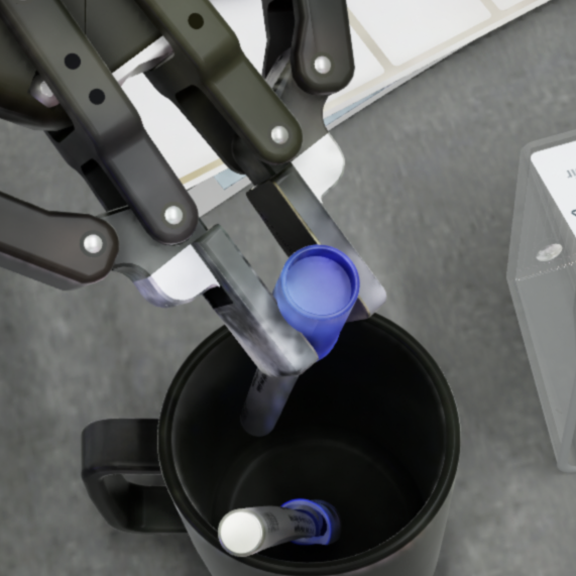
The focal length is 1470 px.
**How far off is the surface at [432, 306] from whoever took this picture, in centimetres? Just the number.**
53.5

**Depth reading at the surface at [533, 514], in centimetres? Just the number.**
50.1

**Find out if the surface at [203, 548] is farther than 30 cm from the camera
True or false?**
True.

